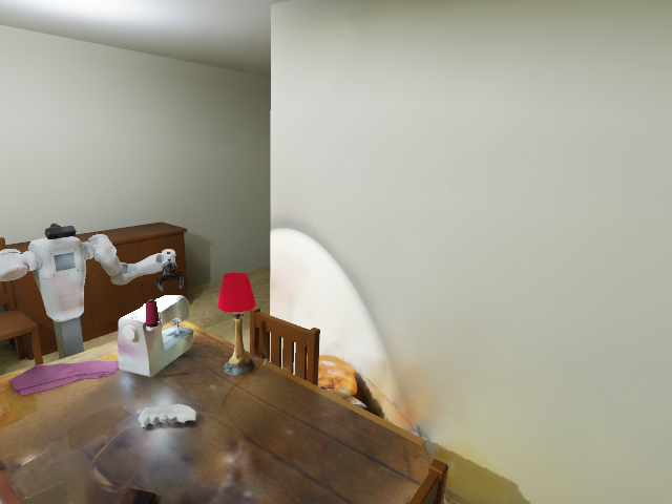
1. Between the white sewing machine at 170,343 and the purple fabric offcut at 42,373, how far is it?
~0.55 meters
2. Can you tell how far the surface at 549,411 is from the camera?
The surface at 549,411 sits about 1.81 meters away.
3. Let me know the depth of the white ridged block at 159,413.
Somewhere near 1.56 meters.
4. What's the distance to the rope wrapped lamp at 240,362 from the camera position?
Roughly 1.92 meters.
